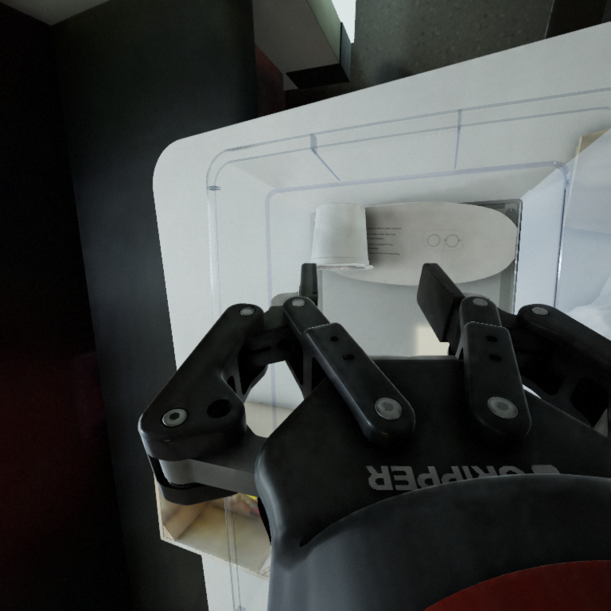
Operator: Depth reading at the white container at (334,223)?
Robot: Maybe 236 mm.
Operator: Point (318,412) closer than point (53,485)?
Robot: yes
Operator: Is point (358,500) in excess of 100 mm from the lens?
Robot: no
Operator: Report the depth value at point (492,32).
Robot: Around 809 mm.
Operator: Tell me the distance from the camera to point (104,100).
Robot: Roughly 689 mm.
Operator: How far off is point (450,412) from whoever took this picture?
Robot: Somewhere near 81 mm.
Operator: please estimate depth for point (337,444)
Robot: It's about 74 mm away.
